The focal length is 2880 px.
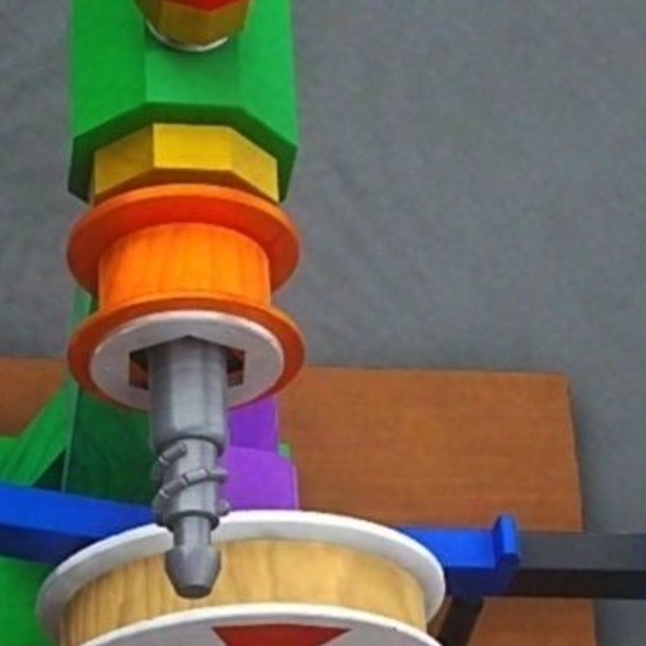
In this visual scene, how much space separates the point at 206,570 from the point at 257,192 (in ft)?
0.188

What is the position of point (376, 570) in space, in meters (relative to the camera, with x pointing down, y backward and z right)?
(0.042, -0.488, 0.009)

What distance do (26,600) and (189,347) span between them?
0.512 ft

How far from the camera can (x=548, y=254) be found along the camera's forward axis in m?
0.614

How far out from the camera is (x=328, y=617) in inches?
18.64

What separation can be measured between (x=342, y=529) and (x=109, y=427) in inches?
1.87

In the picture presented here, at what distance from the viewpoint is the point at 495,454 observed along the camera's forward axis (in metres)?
0.578

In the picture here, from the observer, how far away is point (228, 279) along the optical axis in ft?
1.299

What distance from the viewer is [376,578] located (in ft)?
1.600

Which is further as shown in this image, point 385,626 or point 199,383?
point 385,626

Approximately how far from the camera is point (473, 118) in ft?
2.069

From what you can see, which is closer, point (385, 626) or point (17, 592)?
point (385, 626)

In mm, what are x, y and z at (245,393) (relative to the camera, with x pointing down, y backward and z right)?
(10, -408, -11)

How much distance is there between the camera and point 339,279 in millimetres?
604

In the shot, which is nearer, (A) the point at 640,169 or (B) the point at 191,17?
(B) the point at 191,17

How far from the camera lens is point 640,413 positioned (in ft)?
1.956

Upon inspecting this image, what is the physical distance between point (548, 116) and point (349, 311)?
0.070 meters

